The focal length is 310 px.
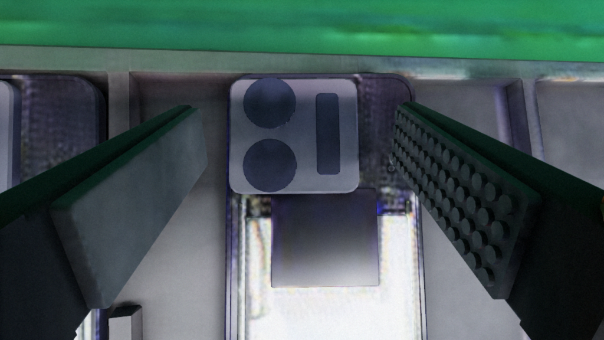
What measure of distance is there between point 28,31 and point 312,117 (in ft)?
0.45

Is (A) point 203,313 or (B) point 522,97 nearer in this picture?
(A) point 203,313

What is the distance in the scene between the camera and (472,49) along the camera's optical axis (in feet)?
0.60

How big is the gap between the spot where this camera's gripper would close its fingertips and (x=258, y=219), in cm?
3.8

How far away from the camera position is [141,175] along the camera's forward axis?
6.2cm

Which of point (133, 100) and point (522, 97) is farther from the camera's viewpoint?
point (522, 97)

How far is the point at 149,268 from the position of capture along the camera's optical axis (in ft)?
0.39

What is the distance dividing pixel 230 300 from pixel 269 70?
9.3 cm

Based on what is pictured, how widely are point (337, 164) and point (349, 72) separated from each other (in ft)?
0.15

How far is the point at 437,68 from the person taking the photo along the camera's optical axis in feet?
0.47

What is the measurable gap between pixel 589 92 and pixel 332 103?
15.7cm

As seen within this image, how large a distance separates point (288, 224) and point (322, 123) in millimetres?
41

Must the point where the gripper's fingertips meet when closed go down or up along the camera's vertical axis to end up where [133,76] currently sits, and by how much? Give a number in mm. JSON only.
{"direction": "up", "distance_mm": 22}

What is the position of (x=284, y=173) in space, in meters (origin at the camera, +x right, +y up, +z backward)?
(-0.007, -0.001, -0.116)

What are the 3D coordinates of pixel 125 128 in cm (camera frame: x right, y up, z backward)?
(-6.6, 1.6, -11.5)

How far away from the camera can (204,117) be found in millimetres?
129

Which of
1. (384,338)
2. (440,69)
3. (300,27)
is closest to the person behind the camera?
(384,338)

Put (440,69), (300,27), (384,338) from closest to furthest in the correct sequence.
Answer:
(384,338)
(440,69)
(300,27)

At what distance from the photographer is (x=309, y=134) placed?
0.12m

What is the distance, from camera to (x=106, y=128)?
12.2 cm

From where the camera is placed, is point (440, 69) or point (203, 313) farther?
point (440, 69)

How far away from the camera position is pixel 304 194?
11.9 centimetres

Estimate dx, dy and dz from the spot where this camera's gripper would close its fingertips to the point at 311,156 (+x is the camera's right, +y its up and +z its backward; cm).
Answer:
(0.5, -1.0, -0.6)

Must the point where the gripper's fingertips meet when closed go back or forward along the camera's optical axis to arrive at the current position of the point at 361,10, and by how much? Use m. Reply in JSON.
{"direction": "forward", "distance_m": 0.060}

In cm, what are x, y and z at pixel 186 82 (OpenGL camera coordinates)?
(-4.9, 3.7, -12.9)

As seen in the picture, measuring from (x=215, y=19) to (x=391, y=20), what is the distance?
0.10 metres

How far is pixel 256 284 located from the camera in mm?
116
